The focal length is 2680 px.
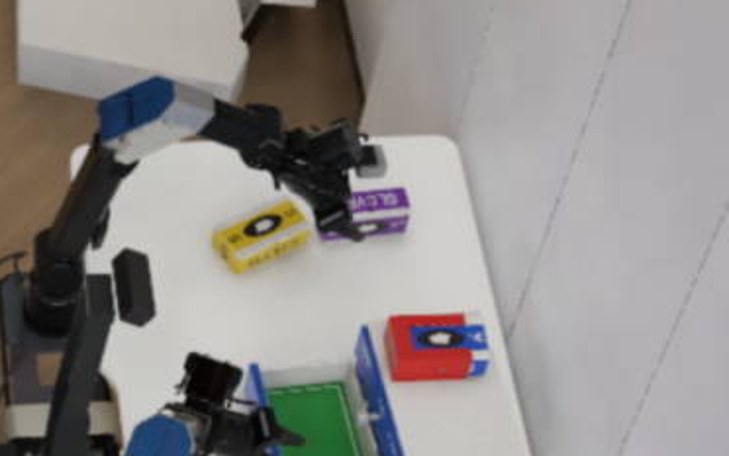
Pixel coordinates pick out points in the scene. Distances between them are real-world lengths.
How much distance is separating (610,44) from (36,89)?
1877mm

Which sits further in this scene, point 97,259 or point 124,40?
point 124,40

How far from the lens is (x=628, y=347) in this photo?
3.39 metres

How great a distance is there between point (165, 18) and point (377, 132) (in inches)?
24.32

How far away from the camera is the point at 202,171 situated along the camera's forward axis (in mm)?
4027

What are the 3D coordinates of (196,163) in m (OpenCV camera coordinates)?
(-0.252, -0.097, 4.034)

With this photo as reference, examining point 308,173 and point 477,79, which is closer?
point 308,173

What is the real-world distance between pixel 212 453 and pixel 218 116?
44.6cm

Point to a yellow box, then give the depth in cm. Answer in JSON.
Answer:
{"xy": [267, 228], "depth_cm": 392.5}

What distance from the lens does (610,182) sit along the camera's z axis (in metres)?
3.44

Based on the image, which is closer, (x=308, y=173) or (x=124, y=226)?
(x=308, y=173)

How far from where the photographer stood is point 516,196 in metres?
3.85

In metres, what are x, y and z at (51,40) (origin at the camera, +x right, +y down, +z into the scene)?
(-0.581, -0.350, 4.980)

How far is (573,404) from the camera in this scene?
3.62 metres

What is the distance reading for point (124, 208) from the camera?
12.992 ft

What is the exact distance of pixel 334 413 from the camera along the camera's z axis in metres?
3.78

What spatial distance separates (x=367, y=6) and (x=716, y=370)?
6.991 feet

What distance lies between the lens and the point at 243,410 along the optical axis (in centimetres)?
377.8
